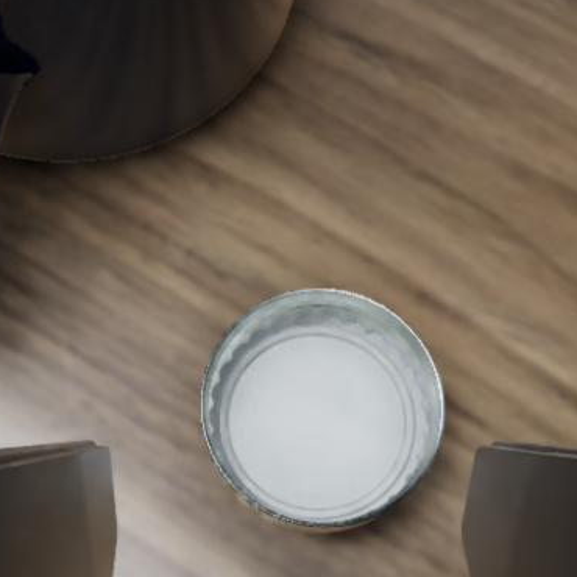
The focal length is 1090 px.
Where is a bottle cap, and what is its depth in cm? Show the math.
Location: (342, 396)
Opposite edges: (267, 299), (376, 517)
Span in the image = √((376 − 267)² + (517 − 299)²) = 244 px
Physical span ≈ 3.8 cm
Depth = focal length × physical span ÷ span in the image = 1090 × 3.8 ÷ 244 = 17.0 cm
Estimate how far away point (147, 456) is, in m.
0.182
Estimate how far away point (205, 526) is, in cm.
17.9
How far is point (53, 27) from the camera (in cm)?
15.3
